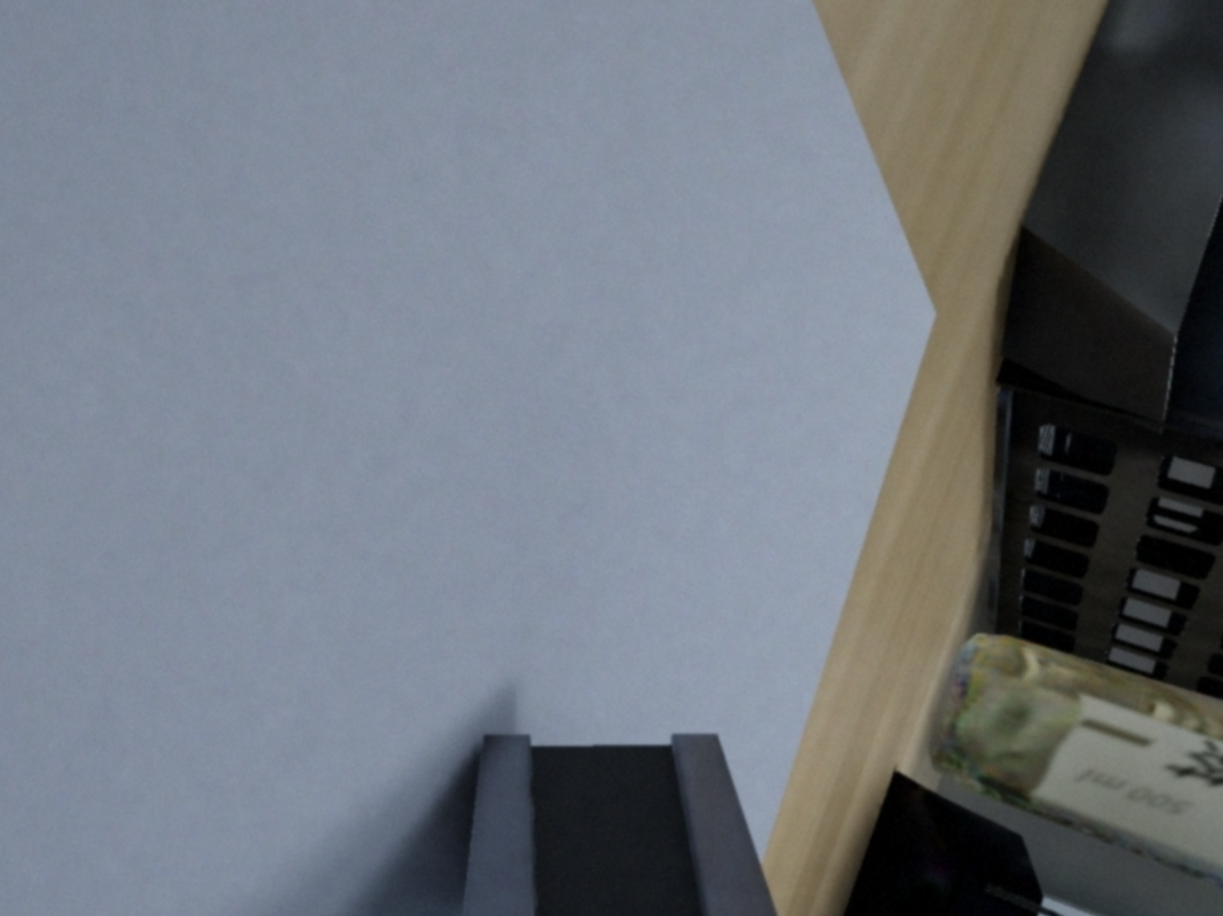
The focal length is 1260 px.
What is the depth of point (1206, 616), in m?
0.443
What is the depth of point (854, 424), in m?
0.219
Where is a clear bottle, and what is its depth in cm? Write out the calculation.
Pixel: (1177, 810)
Endpoints: (1114, 846), (1162, 683)
Apparent size = √((1162 - 1114)² + (846 - 683)²) = 170 px
Actual size ≈ 6.0 cm
Distance = focal length × actual size / apparent size = 1260 × 6.0 / 170 = 44.5 cm
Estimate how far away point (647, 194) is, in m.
0.119
